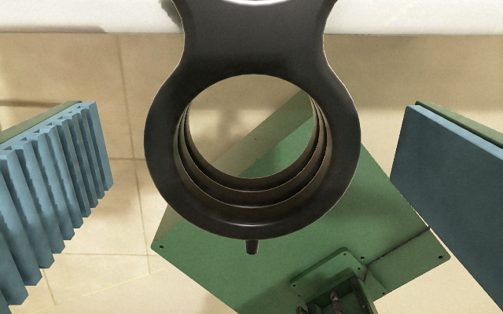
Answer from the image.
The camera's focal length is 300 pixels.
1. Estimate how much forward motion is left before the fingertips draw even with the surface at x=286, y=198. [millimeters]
roughly 7mm
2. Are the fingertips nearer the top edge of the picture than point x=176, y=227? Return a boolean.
true
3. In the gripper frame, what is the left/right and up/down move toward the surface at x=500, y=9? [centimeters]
7.7cm right and 3.3cm up
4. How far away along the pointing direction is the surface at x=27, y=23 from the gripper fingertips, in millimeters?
roughly 28mm
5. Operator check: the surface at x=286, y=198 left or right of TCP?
right
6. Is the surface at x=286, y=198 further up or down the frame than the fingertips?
down
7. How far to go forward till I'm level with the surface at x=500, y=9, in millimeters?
roughly 26mm
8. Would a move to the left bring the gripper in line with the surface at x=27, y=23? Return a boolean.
true
